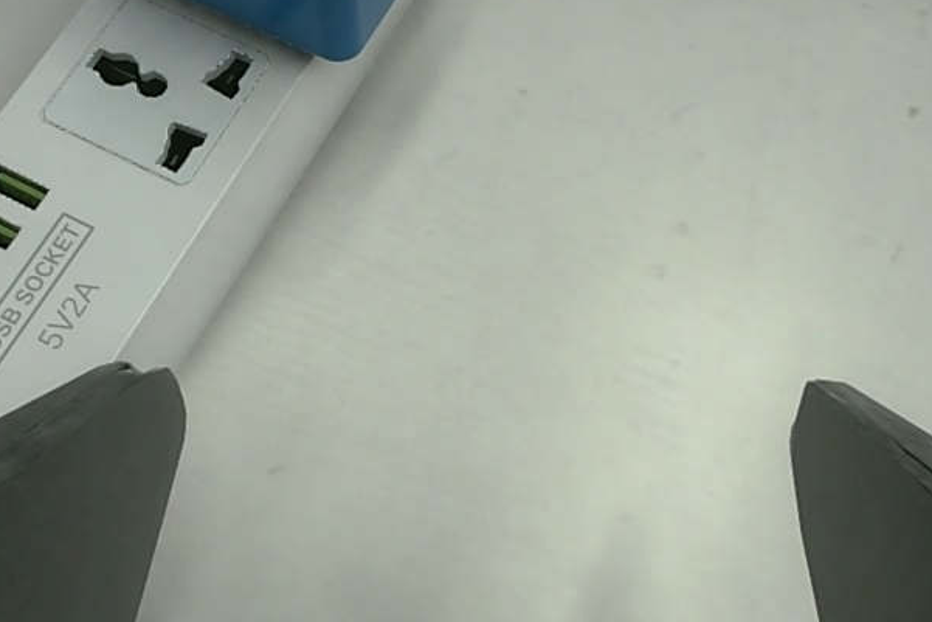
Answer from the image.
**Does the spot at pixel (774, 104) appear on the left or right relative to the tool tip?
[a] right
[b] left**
a

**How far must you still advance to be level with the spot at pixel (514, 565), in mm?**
15 millimeters

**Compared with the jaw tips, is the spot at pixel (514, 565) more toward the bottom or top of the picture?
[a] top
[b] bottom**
b

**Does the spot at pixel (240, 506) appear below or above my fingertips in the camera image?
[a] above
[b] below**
b

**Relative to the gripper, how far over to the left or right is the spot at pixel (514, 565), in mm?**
8 millimeters to the right

